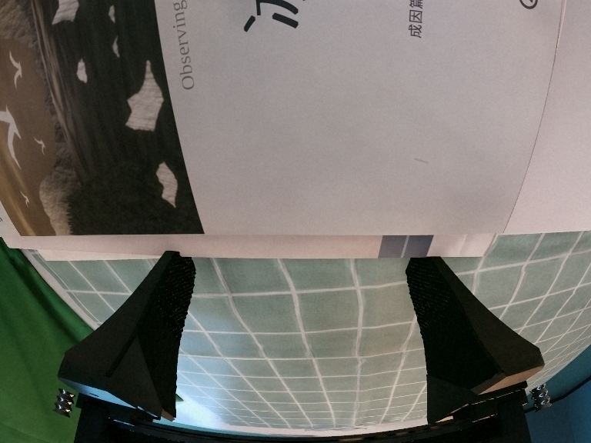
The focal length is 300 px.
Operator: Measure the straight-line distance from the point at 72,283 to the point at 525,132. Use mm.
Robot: 285 millimeters
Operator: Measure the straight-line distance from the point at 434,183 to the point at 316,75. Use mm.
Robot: 43 millimeters
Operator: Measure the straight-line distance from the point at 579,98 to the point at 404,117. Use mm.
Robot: 102 millimeters
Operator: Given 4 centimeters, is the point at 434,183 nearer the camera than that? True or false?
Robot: false
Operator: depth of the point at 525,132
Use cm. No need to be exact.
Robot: 6 centimeters
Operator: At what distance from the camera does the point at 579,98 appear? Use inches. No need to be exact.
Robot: 3 inches
